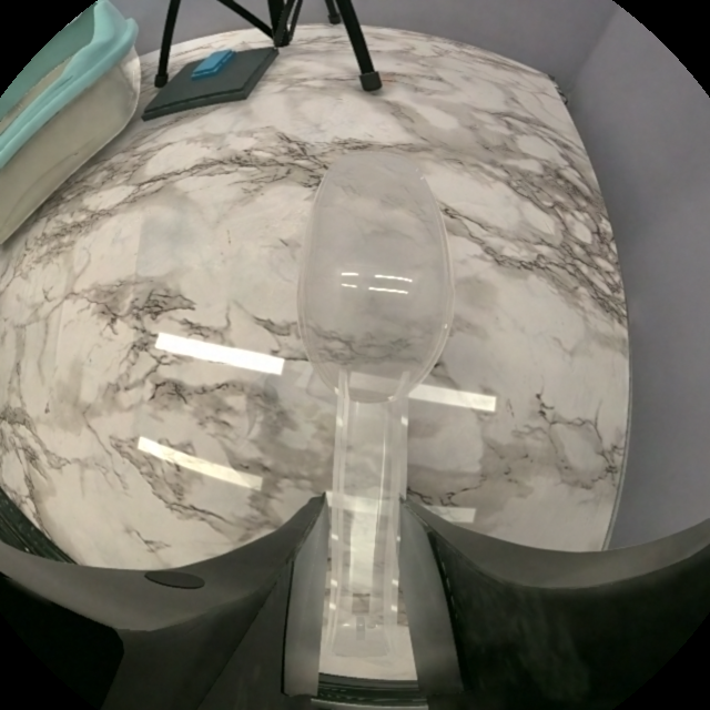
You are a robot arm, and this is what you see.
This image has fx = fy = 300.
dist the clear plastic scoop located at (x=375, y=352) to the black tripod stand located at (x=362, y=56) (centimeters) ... 27
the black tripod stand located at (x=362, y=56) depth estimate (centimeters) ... 17
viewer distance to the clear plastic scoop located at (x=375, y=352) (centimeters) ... 9
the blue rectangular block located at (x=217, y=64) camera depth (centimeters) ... 19
